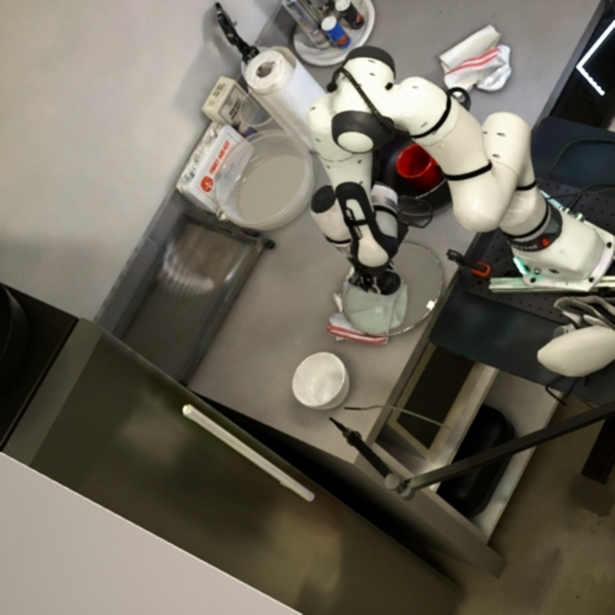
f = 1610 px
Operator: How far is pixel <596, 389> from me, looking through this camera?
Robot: Approximately 3.33 m.
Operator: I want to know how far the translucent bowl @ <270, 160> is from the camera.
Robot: It's 4.03 m away.
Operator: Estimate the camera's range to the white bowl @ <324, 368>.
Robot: 3.69 m from the camera.
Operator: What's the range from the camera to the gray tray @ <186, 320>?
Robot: Estimated at 3.96 m.
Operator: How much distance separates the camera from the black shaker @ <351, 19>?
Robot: 4.08 m from the camera.
